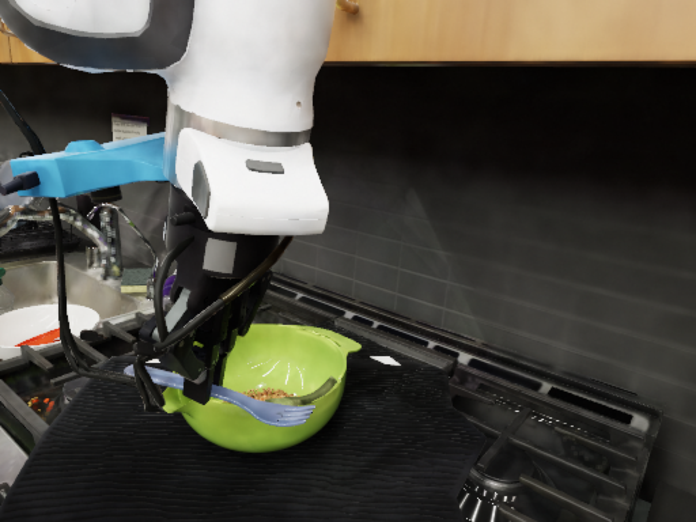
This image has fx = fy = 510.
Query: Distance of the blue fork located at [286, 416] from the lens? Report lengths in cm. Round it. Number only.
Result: 39
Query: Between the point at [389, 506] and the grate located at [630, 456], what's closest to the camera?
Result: point at [389, 506]
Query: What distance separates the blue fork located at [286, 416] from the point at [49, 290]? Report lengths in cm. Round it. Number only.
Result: 130
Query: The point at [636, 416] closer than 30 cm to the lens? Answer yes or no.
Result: No
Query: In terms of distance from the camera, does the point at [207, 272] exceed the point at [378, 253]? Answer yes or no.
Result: No
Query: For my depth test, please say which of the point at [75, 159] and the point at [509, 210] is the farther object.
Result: point at [509, 210]
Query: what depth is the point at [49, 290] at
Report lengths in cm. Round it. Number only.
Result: 142
